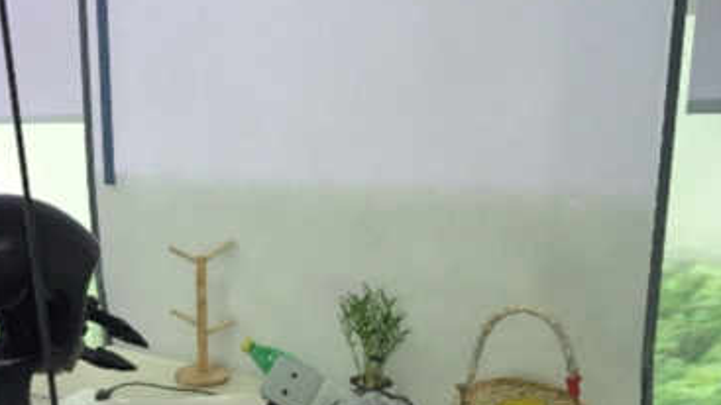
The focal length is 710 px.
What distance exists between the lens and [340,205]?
1.361 metres

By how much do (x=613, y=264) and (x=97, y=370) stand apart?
101.8 cm

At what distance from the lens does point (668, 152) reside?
3.791ft

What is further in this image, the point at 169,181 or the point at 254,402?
the point at 169,181

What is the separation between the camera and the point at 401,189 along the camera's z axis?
1.313 meters

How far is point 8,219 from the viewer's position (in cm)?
48.0

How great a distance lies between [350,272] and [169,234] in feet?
1.420

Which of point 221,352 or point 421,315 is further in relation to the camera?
point 221,352

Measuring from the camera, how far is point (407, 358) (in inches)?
52.85

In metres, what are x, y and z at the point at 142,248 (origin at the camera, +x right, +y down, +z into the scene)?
(-0.497, 0.106, 1.562)

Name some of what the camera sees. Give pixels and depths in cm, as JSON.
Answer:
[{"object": "green potted plant", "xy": [360, 380], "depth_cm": 129.6}, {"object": "wooden mug tree stand", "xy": [221, 376], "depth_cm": 143.3}]

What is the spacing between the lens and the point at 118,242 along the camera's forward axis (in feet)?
5.211

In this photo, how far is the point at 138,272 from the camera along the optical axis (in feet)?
5.165

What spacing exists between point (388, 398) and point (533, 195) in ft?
2.096

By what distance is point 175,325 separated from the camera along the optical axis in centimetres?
154.8

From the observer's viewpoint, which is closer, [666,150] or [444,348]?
[666,150]

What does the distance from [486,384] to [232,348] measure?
0.546 m

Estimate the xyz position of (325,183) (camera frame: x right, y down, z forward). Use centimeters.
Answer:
(-7.2, -3.3, 136.9)
